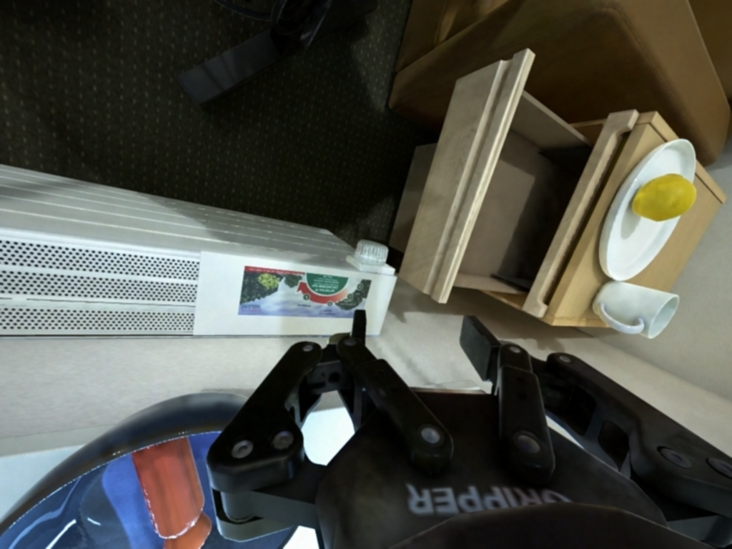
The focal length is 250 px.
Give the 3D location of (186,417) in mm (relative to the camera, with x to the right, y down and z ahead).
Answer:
(-110, 87, 155)

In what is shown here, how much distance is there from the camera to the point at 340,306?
431mm

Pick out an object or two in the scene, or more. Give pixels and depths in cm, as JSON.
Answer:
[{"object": "white mug", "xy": [616, 312], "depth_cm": 50.1}, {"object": "drawer", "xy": [545, 287], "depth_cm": 51.4}, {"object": "yellow lemon", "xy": [650, 199], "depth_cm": 42.8}]

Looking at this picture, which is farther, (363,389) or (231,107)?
(231,107)

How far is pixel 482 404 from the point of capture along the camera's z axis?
86mm

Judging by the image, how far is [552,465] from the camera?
6.1cm

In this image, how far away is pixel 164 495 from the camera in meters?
0.170

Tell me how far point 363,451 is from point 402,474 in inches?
0.45

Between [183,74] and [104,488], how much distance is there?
2.752ft

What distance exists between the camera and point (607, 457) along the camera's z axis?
8.9 centimetres

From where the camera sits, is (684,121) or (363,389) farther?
(684,121)

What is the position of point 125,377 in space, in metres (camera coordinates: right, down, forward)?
(-0.253, 0.108, 0.267)

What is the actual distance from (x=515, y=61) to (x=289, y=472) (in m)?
0.517

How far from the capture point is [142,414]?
0.531ft

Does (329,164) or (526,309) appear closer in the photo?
(526,309)

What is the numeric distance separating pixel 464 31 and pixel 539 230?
1.661ft

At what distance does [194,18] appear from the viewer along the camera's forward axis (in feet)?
2.187

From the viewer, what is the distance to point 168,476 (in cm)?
17.0
